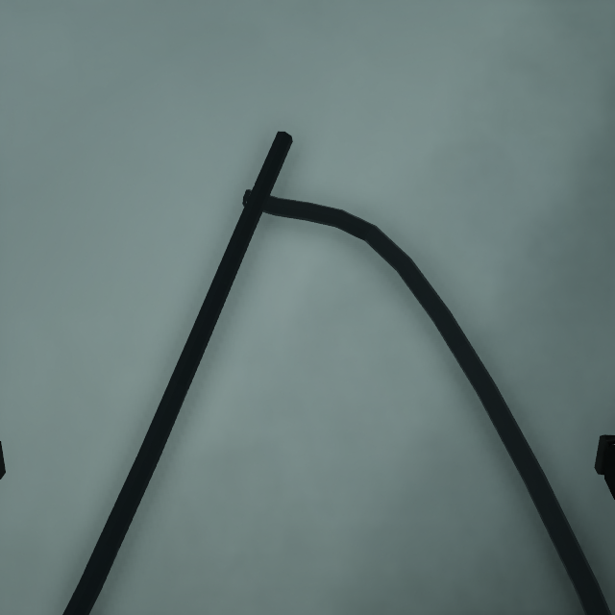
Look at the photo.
the spot at pixel (597, 102) vs the spot at pixel (144, 578) closest ... spot at pixel (144, 578)
the spot at pixel (240, 476) ↔ the spot at pixel (296, 326) distance (m) ... 0.04
estimated depth of the spot at pixel (150, 513) (m) ... 0.15
the spot at pixel (240, 476) depth estimate (m) ... 0.15
d(the spot at pixel (150, 513), the spot at pixel (159, 335)) (m) ... 0.05
the spot at pixel (296, 326) observed depth (m) ... 0.16
